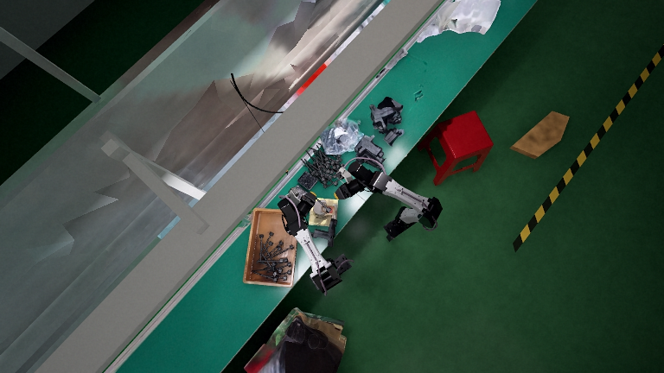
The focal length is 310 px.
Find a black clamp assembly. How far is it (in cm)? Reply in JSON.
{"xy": [330, 241], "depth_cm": 161.3}
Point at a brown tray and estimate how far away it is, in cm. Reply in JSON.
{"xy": [261, 224], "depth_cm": 171.1}
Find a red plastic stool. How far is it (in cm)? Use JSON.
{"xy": [462, 129], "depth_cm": 207.1}
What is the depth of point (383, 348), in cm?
215.7
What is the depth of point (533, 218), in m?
2.32
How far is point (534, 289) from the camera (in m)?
2.18
